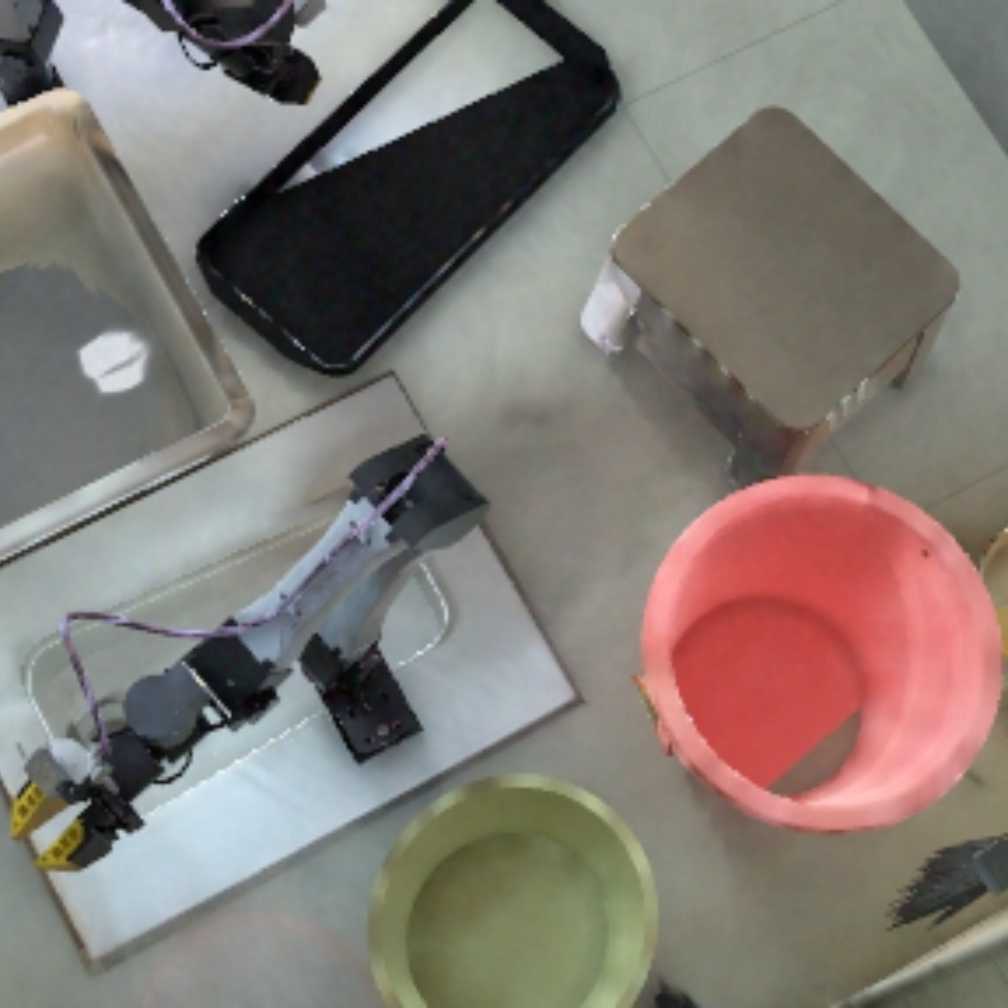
how wide the pink plastic bucket at (754, 582) is? Tell me briefly. Somewhere near 0.35 m.
How broad is the small stool at (782, 250)? Tell me briefly. About 0.32 m.
Depth estimate for the long black tray at (400, 211), please. Answer in a sentence. I'd say 2.42 m.
Which lies at a shorter distance from the camera: the broom at (1002, 862) or the pink plastic bucket at (754, 582)? Tell me briefly. The broom, it seems.
